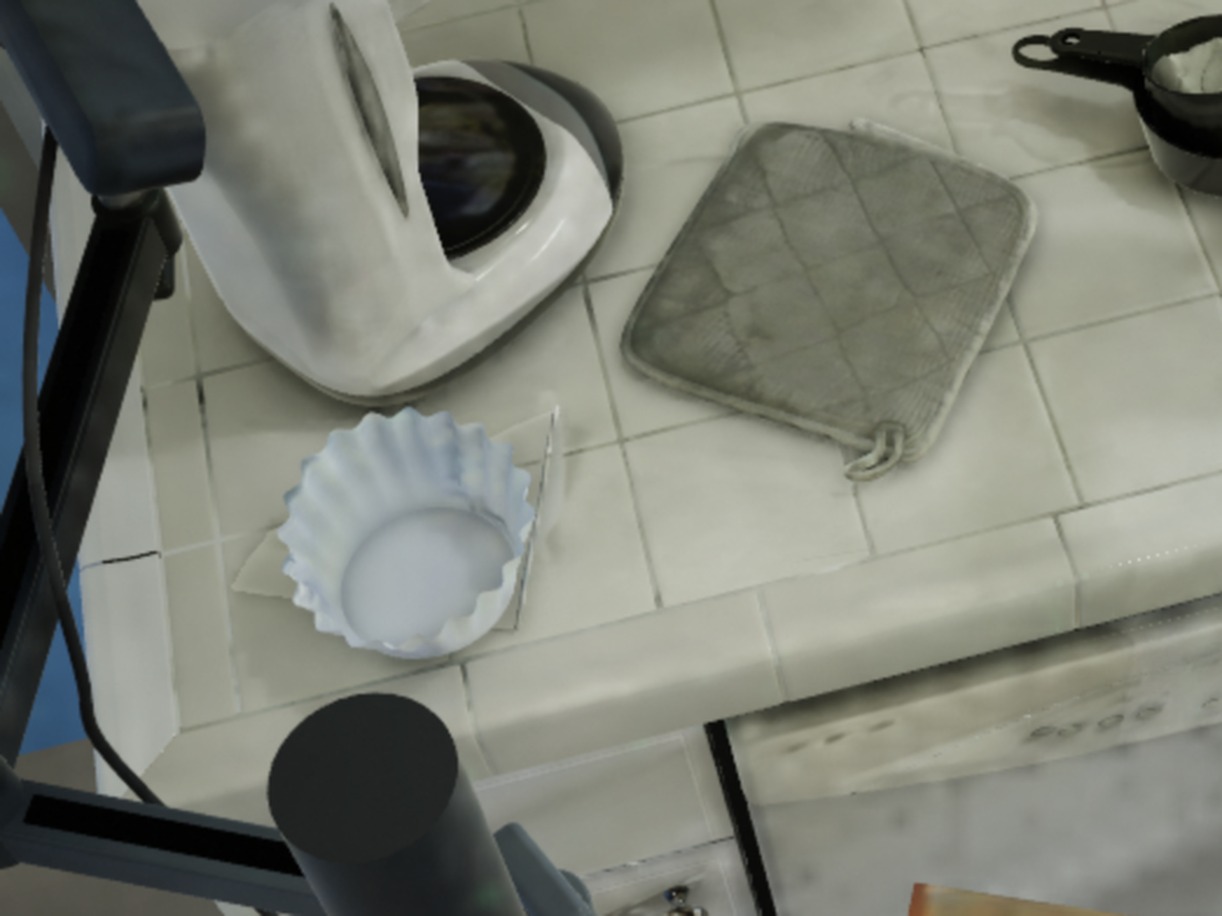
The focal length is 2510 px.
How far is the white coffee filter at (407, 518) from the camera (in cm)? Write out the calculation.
Physical size ≈ 13.1 cm
Opposite edges: (283, 496), (534, 542)
Size in pixels = √((534 - 283)² + (542 - 496)²) = 255 px
Depth = focal length × physical size / size in pixels = 2510 × 13.1 / 255 = 128.9 cm
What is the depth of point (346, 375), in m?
1.342
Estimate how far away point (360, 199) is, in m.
1.247
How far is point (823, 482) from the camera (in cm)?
132.6
